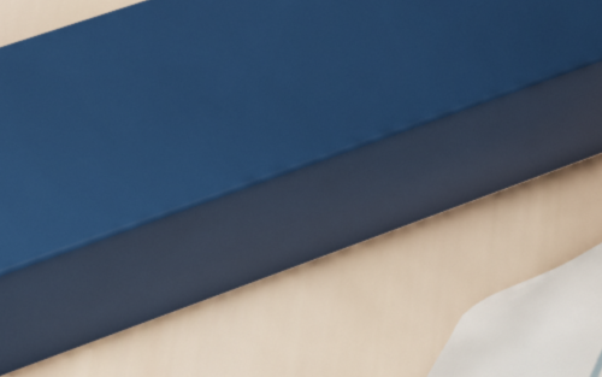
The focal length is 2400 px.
The distance between the camera and the spot at pixel (118,286) comes out to 46 centimeters.
By my estimate, the spot at pixel (81,331) is 47 centimeters from the camera.
From the viewpoint of this photo, the spot at pixel (48,223) is 45 centimeters away.
The real-world distance between the spot at pixel (248,269) and the spot at pixel (306,164) is approximately 3 centimeters.
The z-distance from the camera to the spot at pixel (446,154) is 48 centimeters.
Looking through the camera, the spot at pixel (306,164) is about 46 centimeters away.
